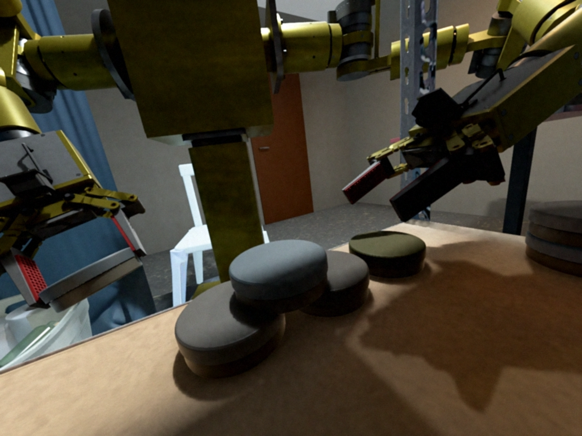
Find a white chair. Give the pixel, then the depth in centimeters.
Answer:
[200, 238], 106.3 centimeters

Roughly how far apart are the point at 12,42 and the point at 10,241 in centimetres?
53.1

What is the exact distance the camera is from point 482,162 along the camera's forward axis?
14.7 cm

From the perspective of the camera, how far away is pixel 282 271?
14.1 centimetres

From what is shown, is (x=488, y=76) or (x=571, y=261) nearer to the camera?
(x=571, y=261)

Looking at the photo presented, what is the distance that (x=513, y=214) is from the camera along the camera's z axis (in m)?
1.146

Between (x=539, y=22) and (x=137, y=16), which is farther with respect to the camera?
(x=137, y=16)

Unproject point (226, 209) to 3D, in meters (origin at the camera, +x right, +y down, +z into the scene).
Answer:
(-0.170, -0.022, 0.537)

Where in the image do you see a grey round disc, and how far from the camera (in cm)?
(112,276), 19.9 cm

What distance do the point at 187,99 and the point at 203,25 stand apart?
15.3 centimetres

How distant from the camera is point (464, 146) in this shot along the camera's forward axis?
6.18 inches

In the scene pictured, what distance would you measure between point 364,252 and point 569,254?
162 mm

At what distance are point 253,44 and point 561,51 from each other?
490mm

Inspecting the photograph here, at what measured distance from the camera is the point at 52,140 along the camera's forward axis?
258mm

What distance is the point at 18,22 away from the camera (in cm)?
42.9

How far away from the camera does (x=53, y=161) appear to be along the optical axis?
245 millimetres

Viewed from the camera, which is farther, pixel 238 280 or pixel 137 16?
pixel 137 16

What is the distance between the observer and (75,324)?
1.594ft

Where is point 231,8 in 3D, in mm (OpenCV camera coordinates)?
(-127, -449, 437)
